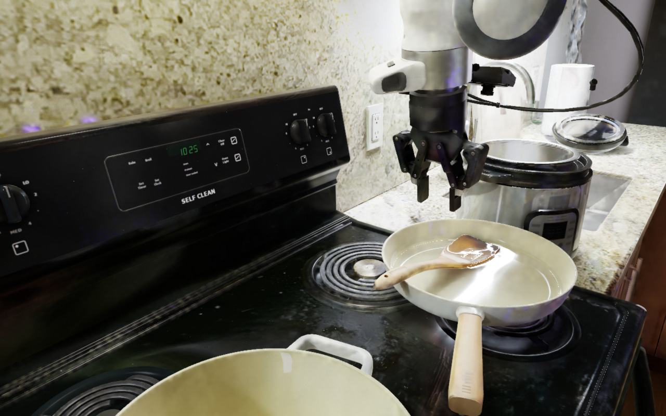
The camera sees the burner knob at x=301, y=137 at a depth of 33.0 in.
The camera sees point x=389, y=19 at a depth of 45.9 in.
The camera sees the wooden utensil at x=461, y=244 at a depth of 32.6 in.
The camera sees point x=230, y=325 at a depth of 26.3 in.
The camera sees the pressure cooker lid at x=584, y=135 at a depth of 67.8 in.
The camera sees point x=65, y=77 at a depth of 24.6 in.
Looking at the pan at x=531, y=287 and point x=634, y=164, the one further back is point x=634, y=164.
